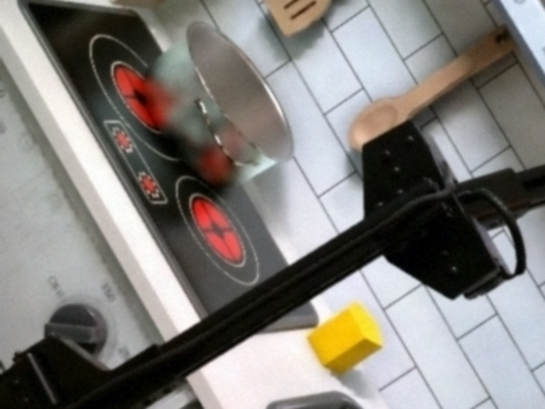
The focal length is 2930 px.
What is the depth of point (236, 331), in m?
1.662
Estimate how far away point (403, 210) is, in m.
1.642
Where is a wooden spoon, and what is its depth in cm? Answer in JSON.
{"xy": [428, 89], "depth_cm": 212.6}
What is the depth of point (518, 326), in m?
2.132
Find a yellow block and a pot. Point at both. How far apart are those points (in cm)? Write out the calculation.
Yellow block: pixel (353, 328), depth ≈ 209.1 cm
Pot: pixel (186, 92), depth ≈ 206.0 cm
Offset across the image ≈ 20.3 cm
Depth offset = 209.1 - 206.0 = 3.1 cm
Total distance = sqrt(offset across the image^2 + depth offset^2) = sqrt(20.3^2 + 3.1^2) = 20.5 cm
